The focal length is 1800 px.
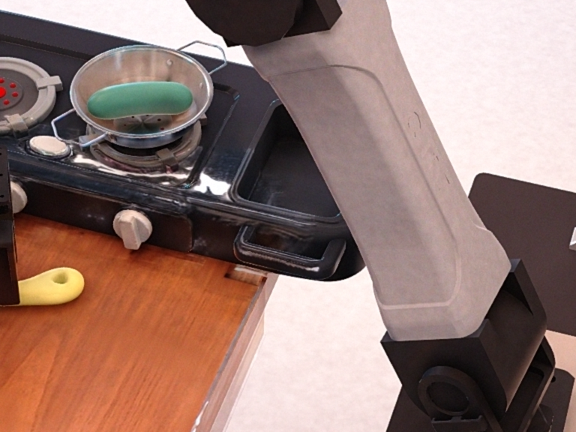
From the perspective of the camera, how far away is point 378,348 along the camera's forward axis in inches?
84.47

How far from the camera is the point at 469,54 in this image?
2562mm

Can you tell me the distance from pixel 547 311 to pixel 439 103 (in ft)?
4.234

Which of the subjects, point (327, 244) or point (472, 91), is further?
point (472, 91)

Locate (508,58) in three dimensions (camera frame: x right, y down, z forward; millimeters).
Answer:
(312, -224, 2558)

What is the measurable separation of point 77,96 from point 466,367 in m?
0.398

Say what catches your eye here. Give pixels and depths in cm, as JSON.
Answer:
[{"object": "toy knife", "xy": [64, 287], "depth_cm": 118.7}, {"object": "cucumber", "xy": [112, 100], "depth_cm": 123.3}]

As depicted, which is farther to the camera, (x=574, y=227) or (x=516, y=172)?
(x=516, y=172)

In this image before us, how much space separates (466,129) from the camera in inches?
96.15

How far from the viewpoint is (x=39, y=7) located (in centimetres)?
261.2

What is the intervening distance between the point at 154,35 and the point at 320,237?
1426mm

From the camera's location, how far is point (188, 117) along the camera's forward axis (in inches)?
49.38

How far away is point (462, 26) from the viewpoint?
2.608m

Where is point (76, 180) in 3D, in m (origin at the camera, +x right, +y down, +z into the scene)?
(-0.143, -0.024, 1.220)

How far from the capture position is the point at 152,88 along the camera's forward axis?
1240 millimetres

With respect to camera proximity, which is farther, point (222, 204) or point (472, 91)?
point (472, 91)

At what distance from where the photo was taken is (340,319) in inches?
85.74

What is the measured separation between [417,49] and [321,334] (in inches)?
22.67
